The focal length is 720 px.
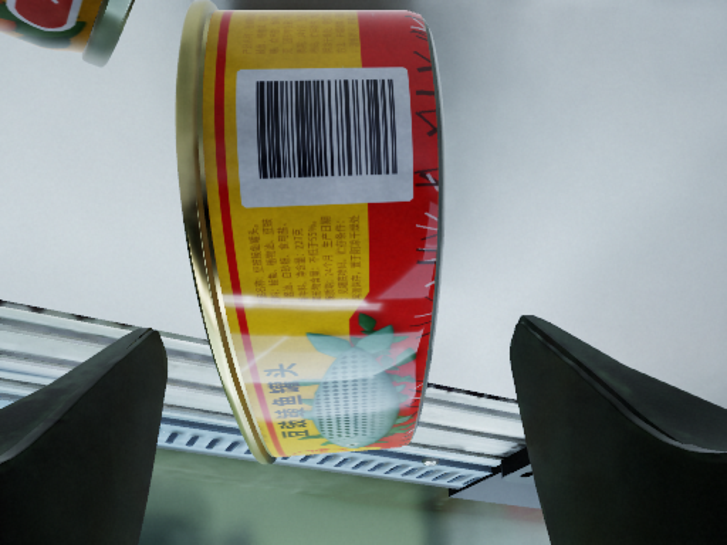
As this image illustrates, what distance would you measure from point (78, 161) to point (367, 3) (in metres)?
0.094

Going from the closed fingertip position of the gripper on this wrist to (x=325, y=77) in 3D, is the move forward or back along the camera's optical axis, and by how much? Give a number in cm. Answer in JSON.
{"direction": "back", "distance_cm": 2.6}

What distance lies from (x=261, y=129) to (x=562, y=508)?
81 mm

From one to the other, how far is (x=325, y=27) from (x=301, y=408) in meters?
0.081

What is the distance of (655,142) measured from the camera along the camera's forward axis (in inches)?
7.54

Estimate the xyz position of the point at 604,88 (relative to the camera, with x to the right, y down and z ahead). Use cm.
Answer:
(5.9, -4.5, 17.5)

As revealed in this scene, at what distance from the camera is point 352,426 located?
0.173 meters

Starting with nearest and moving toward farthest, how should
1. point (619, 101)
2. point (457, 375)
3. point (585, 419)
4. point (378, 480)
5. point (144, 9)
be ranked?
point (585, 419), point (144, 9), point (619, 101), point (457, 375), point (378, 480)

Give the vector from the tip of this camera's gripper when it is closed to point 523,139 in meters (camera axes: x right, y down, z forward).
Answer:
(0.047, -0.044, 0.047)

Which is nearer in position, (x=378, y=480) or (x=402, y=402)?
(x=402, y=402)

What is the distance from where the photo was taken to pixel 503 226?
223 millimetres

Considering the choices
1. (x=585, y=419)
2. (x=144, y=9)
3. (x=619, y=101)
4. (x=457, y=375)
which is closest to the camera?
(x=585, y=419)

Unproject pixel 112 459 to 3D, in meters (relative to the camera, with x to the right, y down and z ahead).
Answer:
(-0.041, 0.030, 0.117)

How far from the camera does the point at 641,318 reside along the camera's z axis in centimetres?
27.5

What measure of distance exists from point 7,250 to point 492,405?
0.739 ft

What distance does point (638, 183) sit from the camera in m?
0.206

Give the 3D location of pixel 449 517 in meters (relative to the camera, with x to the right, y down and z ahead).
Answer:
(0.068, 0.194, 0.570)

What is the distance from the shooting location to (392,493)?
510 millimetres

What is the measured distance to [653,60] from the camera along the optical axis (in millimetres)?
168

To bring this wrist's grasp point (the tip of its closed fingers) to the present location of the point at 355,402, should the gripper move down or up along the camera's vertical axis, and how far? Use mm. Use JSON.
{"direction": "down", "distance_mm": 20}

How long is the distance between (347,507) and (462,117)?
16.61 inches

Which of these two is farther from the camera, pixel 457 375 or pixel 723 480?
pixel 457 375

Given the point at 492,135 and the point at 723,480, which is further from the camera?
the point at 492,135

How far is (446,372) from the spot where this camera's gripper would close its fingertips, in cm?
18.1

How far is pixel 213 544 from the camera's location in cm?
65.2

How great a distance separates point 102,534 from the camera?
0.112m

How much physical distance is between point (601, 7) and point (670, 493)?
11.2 centimetres
